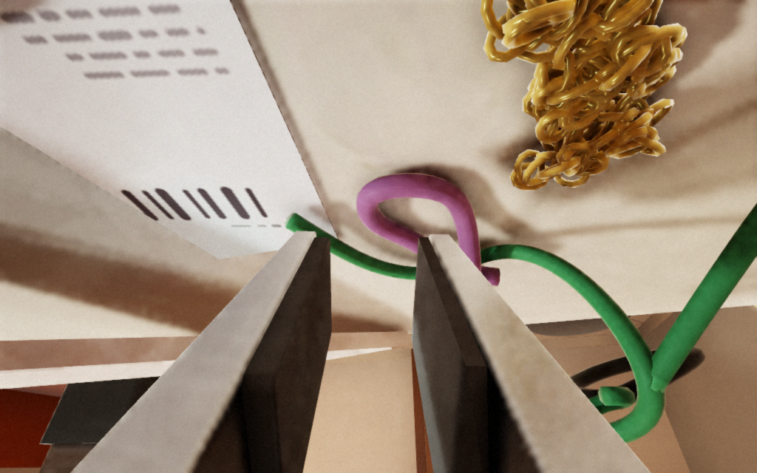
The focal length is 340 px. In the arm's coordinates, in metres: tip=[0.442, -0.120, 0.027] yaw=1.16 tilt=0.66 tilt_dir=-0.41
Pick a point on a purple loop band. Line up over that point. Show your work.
Purple loop band: pixel (445, 191)
Spot straight below the gripper: (373, 194)
Offset right in the picture ~ 0.018 m
Offset up in the picture ~ 0.001 m
Picture right, in the arm's axes = (cos(yaw), sin(yaw)) = (cos(1.16), sin(1.16)) = (0.399, 0.917)
Picture up, in the arm's axes = (-sin(yaw), cos(yaw)) = (-0.917, 0.399)
Move = offset right * picture right + offset up * picture up = 0.018 * (0.399, 0.917) + 0.001 * (-0.917, 0.399) = (0.006, 0.017) m
Goal = tip + move = (0.442, -0.120) + (0.006, 0.017) = (0.448, -0.103) m
Distance to move = sqrt(0.006**2 + 0.017**2) = 0.018 m
Lined up to begin with (within 0.02 m)? 0.018 < 0.02, so yes
